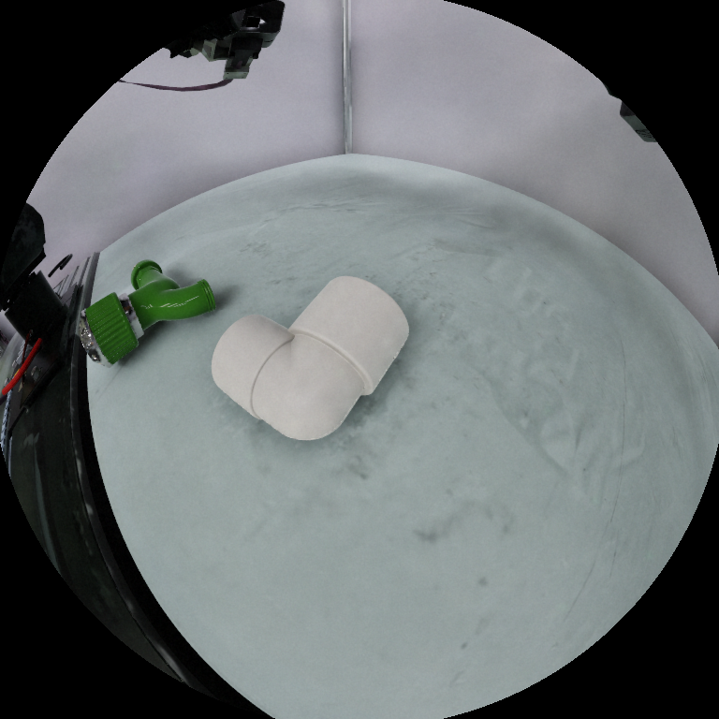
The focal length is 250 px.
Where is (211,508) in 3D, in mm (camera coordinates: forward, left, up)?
(69, 53, -53)

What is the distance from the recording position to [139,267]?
130 mm

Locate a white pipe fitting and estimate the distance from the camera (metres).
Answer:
[337, 327], 0.071 metres

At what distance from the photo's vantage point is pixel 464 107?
335 millimetres

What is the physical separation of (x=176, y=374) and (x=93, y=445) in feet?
0.251

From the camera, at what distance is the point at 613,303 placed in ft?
0.495

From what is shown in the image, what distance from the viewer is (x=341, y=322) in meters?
0.072

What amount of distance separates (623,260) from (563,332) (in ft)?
1.225

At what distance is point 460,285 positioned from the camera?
0.146 metres

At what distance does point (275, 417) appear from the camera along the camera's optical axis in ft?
0.225

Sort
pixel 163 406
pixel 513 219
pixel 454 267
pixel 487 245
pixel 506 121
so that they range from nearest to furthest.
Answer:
1. pixel 163 406
2. pixel 454 267
3. pixel 487 245
4. pixel 513 219
5. pixel 506 121

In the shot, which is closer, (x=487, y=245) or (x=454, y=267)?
(x=454, y=267)

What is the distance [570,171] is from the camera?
0.945ft

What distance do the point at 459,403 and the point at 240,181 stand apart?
571 millimetres

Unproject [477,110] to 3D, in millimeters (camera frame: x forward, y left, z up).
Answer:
(323, -263, 554)

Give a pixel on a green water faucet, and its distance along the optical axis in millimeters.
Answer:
(97,334), 81 millimeters

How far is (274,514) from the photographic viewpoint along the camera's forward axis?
0.070 m

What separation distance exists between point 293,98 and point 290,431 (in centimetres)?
77.0

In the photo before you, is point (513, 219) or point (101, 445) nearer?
point (101, 445)
